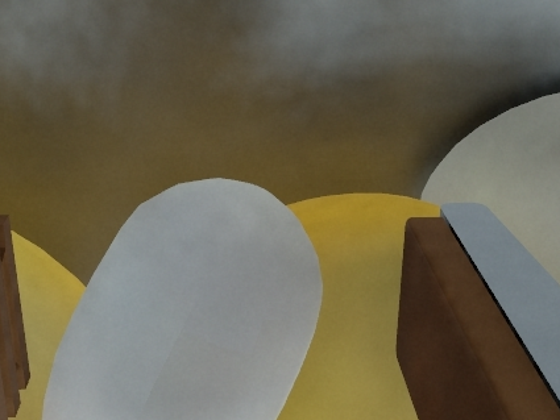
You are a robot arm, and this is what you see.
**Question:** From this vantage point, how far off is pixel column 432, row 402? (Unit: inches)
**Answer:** 2.5 in.

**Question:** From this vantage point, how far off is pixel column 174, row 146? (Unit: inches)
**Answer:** 4.6 in.

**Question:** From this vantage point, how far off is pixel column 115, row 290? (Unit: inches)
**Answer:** 2.7 in.

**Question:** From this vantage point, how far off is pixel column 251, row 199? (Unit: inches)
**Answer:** 2.8 in.

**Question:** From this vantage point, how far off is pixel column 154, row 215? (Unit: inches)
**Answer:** 2.7 in.

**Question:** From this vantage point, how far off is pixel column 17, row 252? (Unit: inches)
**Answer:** 4.4 in.

